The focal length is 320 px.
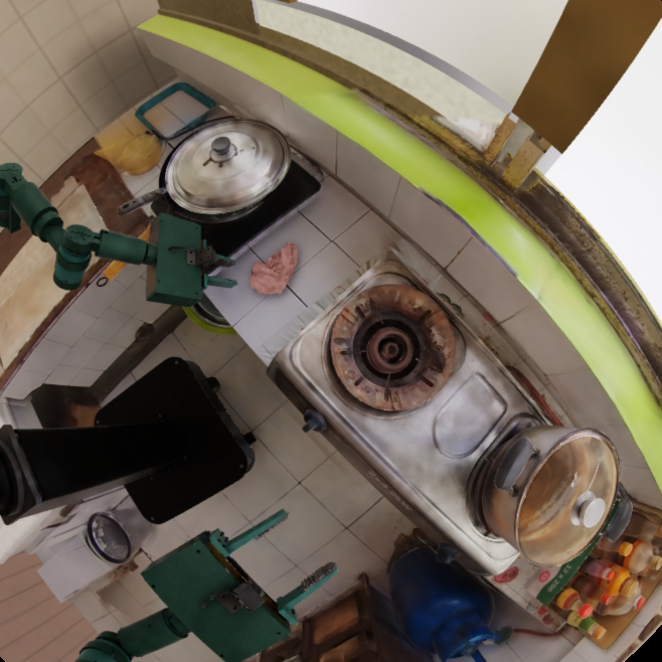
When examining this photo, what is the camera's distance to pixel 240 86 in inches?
22.72

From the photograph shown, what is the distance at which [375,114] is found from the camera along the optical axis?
482 millimetres

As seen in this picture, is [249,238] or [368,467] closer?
[368,467]

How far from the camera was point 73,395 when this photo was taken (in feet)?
4.272

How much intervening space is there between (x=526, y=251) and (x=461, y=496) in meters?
0.469

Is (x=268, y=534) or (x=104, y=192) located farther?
(x=268, y=534)

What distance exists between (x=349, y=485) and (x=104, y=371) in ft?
3.814

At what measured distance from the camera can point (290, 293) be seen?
71.2 cm

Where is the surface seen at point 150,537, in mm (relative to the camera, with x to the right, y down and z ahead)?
(-861, 1031, 1173)

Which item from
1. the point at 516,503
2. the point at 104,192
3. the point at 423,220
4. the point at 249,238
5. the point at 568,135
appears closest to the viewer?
the point at 568,135

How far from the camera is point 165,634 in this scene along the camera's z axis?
20.4cm

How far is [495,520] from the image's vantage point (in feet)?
1.483

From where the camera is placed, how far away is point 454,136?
44.1cm

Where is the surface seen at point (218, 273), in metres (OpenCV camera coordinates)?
(-0.265, -0.136, 0.719)

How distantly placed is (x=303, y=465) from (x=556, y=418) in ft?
3.265

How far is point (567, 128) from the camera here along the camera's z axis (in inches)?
11.32

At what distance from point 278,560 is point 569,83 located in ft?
5.669
